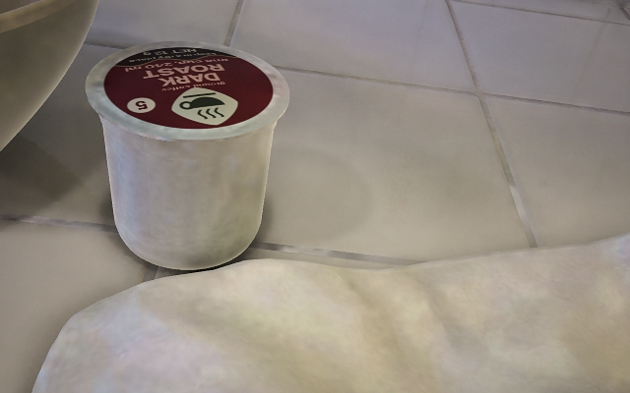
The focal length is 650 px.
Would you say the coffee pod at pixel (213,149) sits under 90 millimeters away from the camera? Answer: No
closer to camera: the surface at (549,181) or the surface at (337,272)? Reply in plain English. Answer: The nearer one is the surface at (337,272).
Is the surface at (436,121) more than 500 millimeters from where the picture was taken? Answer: No
